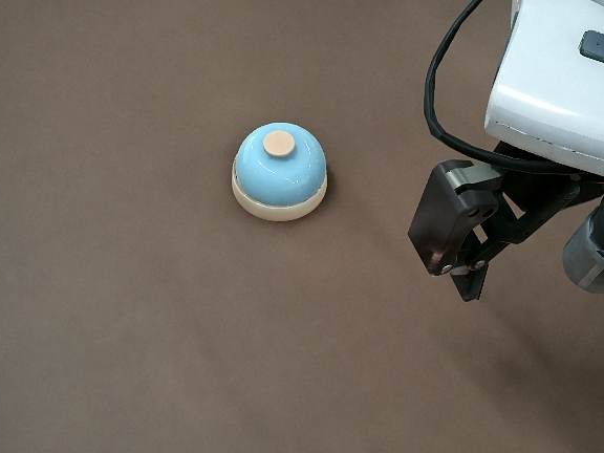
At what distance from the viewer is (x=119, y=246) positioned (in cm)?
53.8

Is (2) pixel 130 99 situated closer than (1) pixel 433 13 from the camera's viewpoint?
Yes

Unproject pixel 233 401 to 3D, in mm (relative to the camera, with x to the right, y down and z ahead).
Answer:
(-40, 102, 484)

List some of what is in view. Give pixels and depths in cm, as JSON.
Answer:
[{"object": "blue bell", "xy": [272, 172], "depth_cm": 52.7}]

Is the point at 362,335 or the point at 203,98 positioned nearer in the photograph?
the point at 362,335

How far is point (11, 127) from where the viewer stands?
589 millimetres

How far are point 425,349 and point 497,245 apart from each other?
13.2 centimetres

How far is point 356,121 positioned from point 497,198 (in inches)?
8.64

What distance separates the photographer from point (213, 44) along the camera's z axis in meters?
0.634

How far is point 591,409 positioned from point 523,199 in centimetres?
17.9

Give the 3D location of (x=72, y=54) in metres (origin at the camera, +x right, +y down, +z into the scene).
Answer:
(-0.172, -0.130, 0.627)

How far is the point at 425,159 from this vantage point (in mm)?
579

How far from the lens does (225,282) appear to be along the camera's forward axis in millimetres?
525

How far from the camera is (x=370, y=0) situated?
66.3 centimetres

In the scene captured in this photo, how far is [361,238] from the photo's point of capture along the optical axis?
21.41 inches

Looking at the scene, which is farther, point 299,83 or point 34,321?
point 299,83

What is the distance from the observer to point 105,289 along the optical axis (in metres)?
0.521

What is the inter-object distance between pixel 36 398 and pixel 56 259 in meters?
0.093
